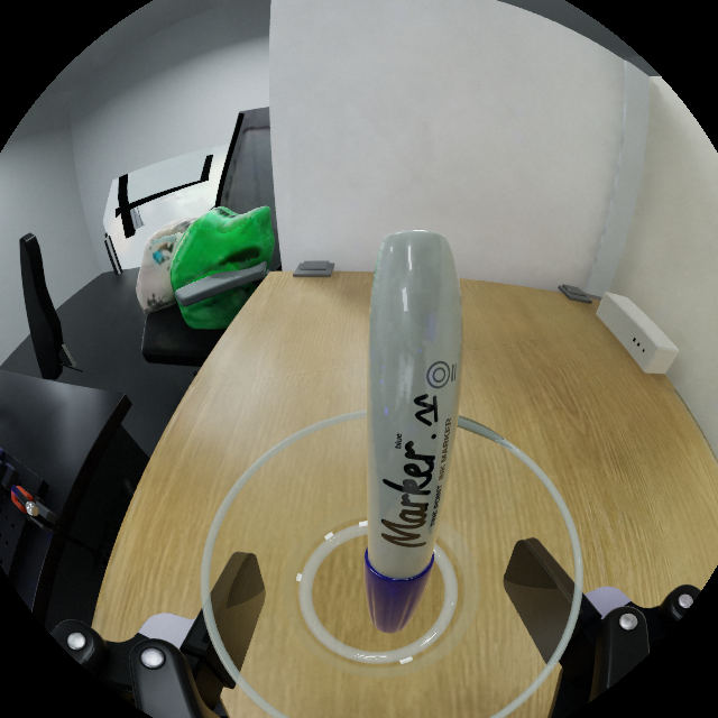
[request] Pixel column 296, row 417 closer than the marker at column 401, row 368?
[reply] no
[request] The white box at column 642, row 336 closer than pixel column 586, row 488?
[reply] no
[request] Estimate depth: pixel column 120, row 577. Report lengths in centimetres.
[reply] Close to 11.8 cm.
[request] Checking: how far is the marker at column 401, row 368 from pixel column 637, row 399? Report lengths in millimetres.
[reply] Around 438 mm.
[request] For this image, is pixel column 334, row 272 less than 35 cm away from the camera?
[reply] no
